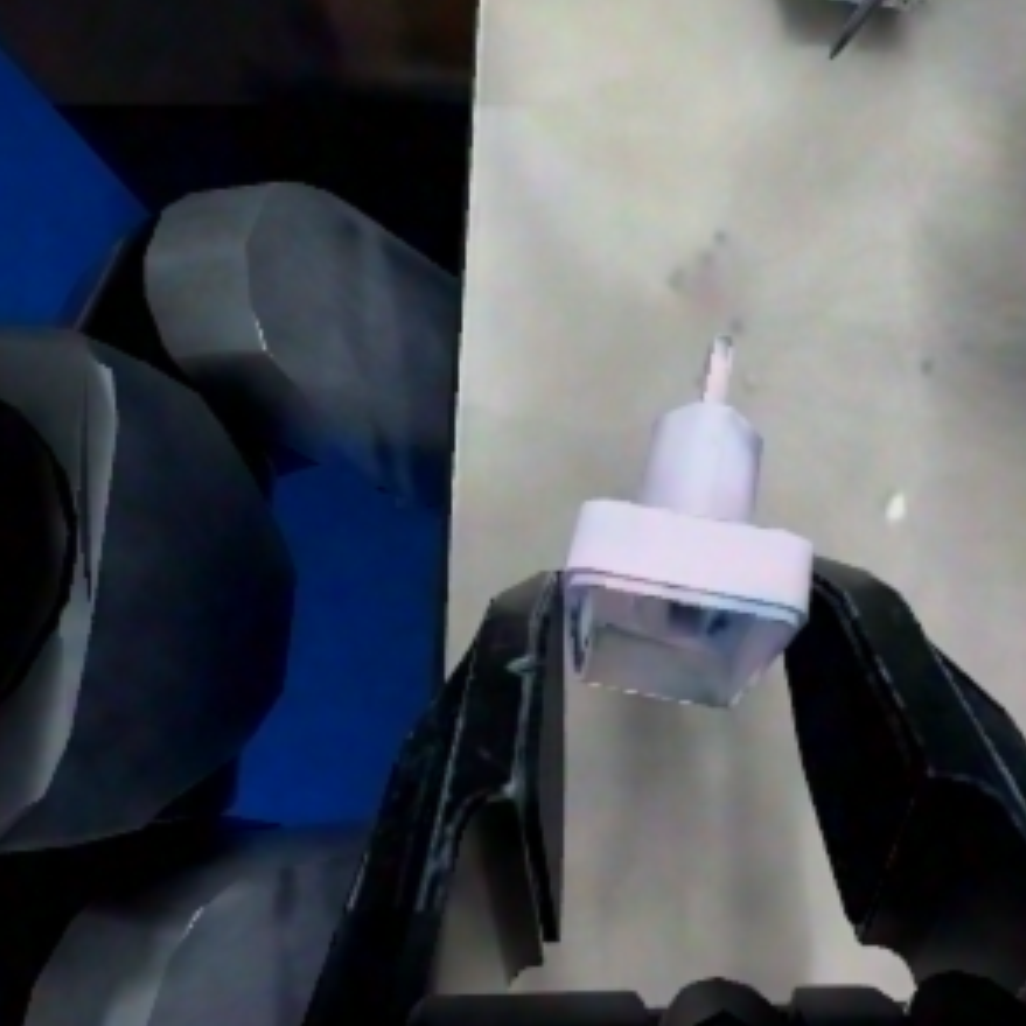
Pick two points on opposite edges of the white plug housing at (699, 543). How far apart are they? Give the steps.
Actual size: about 2.7 cm
Edges: (637, 495), (805, 625)
Size in pixels = sqrt((805 - 637)^2 + (625 - 495)^2) = 212 px
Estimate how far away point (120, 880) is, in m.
0.201
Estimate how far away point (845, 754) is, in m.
0.072
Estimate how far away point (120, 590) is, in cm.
16.3
